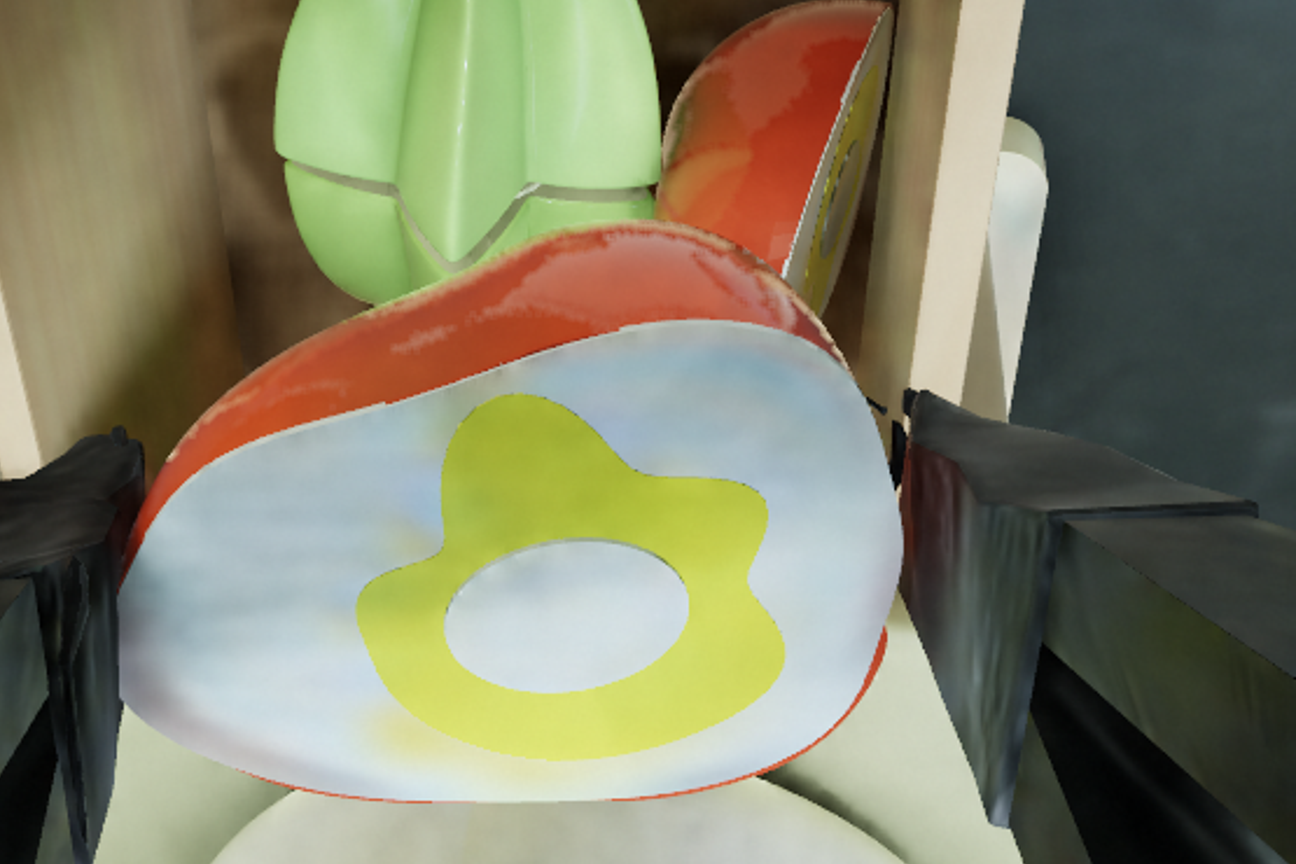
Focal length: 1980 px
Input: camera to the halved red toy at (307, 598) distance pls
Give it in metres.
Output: The halved red toy at (307, 598) sits about 0.130 metres away.
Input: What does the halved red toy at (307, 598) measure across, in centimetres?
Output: It measures about 4.8 centimetres.
